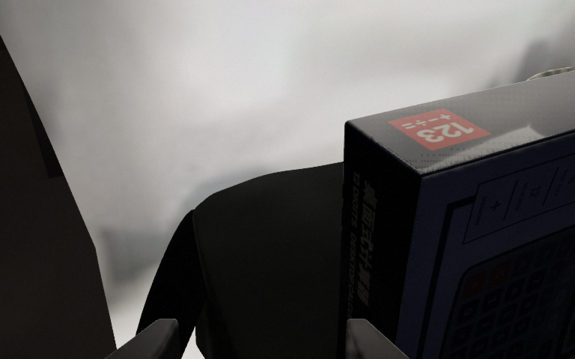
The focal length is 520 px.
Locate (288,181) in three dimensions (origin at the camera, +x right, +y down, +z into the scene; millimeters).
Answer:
(1, 1, 389)

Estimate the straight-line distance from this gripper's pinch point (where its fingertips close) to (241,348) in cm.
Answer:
15.3

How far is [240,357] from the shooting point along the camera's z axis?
253 millimetres

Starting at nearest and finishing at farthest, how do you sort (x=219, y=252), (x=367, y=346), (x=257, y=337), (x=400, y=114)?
(x=367, y=346), (x=400, y=114), (x=257, y=337), (x=219, y=252)

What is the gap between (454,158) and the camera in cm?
14.1

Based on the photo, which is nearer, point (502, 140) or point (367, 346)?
point (367, 346)

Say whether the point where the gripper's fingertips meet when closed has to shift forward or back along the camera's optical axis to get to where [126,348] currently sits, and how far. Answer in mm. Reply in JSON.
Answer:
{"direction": "back", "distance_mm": 17}

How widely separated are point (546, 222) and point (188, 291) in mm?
226

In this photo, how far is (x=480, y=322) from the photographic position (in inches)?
7.45

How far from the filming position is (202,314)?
0.384 m

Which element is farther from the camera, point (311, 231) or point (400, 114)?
point (311, 231)

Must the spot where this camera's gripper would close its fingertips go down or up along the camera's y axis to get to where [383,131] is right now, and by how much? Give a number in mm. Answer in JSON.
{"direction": "up", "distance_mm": 50}

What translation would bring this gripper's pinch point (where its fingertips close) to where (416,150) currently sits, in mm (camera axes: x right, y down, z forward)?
(42, -44, 31)

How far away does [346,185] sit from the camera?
171 mm

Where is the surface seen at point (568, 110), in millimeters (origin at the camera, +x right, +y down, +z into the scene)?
(90, -22, 165)

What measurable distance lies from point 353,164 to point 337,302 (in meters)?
0.141

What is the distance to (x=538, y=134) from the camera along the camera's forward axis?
15.1 centimetres

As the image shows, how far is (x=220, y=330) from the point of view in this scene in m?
0.283

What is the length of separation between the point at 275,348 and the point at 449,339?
100 mm

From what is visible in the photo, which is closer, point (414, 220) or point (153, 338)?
point (153, 338)

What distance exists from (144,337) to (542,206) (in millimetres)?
131

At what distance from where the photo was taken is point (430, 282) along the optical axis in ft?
0.523

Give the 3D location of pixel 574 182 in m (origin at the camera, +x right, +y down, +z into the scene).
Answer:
(0.094, 0.001, 0.169)

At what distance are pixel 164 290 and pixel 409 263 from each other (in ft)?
0.796

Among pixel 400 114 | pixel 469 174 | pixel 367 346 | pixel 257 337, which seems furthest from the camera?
pixel 257 337

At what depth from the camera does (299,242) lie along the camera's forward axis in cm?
32.8

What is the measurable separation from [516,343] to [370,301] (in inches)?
3.08
